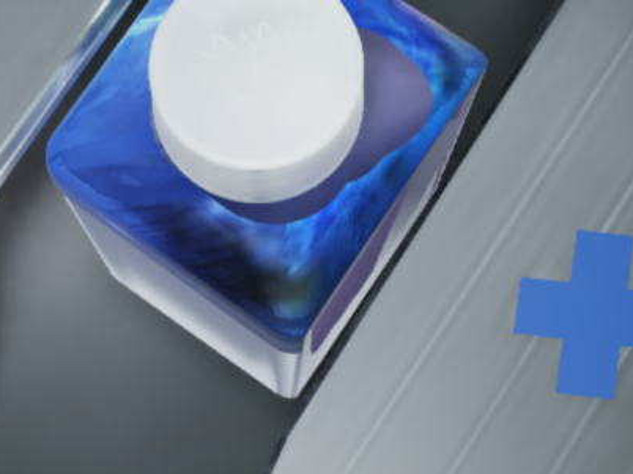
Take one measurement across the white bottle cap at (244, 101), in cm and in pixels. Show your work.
Real span ≈ 3.7 cm
Edge pixels: (152, 101), (363, 101)
Apparent span = 363 - 152 = 211 px
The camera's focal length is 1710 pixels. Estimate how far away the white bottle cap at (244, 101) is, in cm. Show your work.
Distance = focal length · real span / apparent span = 1710 · 3.7 / 211 = 30.0 cm
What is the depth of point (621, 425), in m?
0.32
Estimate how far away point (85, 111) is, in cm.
35.2
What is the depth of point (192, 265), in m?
0.35
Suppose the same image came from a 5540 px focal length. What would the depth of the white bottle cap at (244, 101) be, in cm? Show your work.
Distance = focal length · real span / apparent span = 5540 · 3.7 / 211 = 97.1 cm
